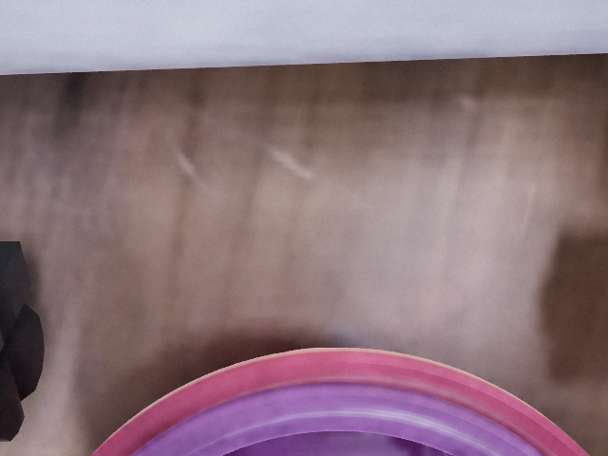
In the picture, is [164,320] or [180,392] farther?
[164,320]

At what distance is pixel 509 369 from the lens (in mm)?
124

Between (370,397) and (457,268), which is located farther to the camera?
(457,268)

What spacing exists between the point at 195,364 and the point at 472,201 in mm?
49

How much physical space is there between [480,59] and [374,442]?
0.058 m

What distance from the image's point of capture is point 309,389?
77mm

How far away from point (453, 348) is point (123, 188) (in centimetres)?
5.6

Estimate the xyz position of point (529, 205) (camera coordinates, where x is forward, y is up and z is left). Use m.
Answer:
(0.123, 0.003, -0.034)

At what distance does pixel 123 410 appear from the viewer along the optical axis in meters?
0.124

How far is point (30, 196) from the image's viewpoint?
4.83 inches

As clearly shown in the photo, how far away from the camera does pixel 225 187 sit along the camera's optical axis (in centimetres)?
12.3

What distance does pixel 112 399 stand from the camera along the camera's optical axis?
0.124m

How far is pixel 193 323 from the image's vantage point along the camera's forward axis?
0.124 m

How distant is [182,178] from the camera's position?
123 mm

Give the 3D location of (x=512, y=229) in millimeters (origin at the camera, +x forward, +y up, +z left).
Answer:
(124, 0, -32)

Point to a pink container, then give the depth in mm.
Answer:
(337, 365), 79 mm

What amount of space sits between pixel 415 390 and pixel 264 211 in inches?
2.00
